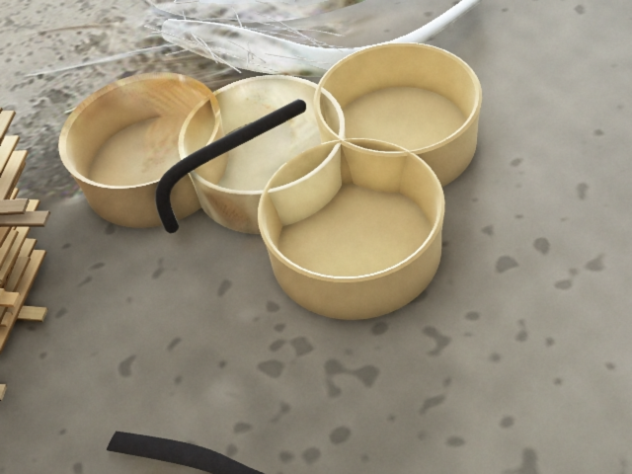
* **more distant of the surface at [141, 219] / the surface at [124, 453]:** the surface at [141, 219]
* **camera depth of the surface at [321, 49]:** 82.2 cm
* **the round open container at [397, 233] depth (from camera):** 69.7 cm
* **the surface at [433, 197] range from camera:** 67.1 cm
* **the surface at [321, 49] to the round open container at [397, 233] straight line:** 24.7 cm
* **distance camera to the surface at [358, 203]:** 72.5 cm
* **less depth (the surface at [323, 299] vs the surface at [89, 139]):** the surface at [323, 299]
